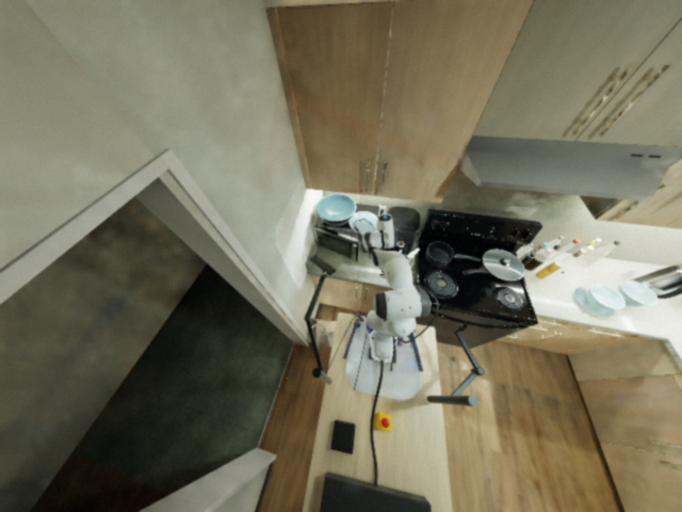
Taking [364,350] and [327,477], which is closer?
[327,477]

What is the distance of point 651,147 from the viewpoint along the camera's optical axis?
794 mm

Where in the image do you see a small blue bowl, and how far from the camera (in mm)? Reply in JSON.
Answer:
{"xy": [640, 292], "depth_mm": 1381}

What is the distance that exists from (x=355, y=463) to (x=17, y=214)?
1.455 meters

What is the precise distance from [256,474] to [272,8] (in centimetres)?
242.5

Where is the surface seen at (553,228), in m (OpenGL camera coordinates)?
(1.591, 0.203, -1.506)

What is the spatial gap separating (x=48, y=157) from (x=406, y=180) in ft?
3.948

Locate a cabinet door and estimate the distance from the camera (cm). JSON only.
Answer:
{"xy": [431, 49], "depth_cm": 71.4}

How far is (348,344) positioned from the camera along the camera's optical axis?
4.397 feet

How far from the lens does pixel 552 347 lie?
1830mm

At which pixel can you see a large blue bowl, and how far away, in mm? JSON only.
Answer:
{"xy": [327, 206], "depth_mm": 1611}

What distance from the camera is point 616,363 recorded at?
5.006 ft

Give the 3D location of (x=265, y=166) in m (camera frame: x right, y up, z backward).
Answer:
(-0.329, 0.389, -0.881)

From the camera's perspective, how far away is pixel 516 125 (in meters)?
0.831

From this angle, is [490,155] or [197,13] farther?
[490,155]

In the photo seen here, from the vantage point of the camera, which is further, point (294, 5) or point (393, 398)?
point (393, 398)

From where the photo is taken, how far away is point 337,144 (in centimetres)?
106.3

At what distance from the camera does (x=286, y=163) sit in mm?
1045

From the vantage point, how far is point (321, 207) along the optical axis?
156.7cm

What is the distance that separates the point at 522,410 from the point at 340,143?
8.583ft
